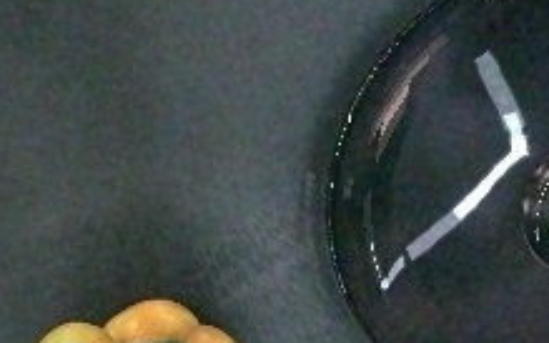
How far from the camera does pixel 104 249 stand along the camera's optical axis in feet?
0.42

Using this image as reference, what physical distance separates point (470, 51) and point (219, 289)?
0.08 m

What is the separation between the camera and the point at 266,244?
134mm

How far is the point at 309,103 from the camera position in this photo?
5.07 inches

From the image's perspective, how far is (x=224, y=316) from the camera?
0.14 meters

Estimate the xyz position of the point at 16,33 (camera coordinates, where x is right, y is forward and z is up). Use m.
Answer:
(-0.060, 0.113, 0.032)

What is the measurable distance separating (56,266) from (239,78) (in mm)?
65

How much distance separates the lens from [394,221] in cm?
12.1

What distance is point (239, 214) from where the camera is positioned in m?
0.13

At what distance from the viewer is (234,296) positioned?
5.35 inches

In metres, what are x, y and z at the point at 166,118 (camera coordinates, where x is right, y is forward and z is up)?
(-0.027, 0.123, 0.013)

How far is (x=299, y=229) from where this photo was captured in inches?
5.32

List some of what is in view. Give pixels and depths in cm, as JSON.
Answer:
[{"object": "toy bell pepper", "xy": [159, 339], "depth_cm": 11.4}]
